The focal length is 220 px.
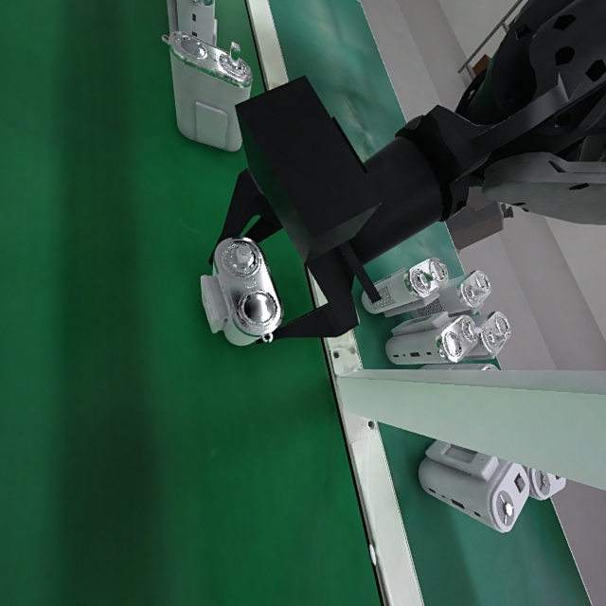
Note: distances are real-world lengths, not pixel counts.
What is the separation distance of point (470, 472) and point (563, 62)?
1.012 ft

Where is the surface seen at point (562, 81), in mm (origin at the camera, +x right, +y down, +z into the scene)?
(105, -89, 88)

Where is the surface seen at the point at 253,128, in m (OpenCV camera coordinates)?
(-0.013, -0.047, 0.058)

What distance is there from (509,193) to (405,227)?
64mm

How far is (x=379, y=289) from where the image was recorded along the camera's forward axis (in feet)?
0.882

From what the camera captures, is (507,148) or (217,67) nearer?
(507,148)

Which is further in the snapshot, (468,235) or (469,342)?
(468,235)

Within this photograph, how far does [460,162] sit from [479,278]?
0.247 meters

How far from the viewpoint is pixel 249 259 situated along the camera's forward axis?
0.148m

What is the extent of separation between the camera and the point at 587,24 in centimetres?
8.4

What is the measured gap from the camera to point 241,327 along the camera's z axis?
142 millimetres

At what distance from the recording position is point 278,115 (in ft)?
0.195

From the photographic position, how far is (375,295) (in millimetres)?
123

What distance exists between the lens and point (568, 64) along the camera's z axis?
3.40 inches

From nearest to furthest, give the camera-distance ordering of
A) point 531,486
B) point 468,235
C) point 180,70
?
1. point 180,70
2. point 531,486
3. point 468,235

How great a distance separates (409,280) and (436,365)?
5.34 inches

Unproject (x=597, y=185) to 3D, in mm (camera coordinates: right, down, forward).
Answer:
(147, -59, 109)

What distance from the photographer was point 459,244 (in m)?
0.862

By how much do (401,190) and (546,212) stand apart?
0.123m

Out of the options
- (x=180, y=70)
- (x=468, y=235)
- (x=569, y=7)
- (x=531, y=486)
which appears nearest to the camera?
(x=569, y=7)

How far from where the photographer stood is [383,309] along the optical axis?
0.278 metres
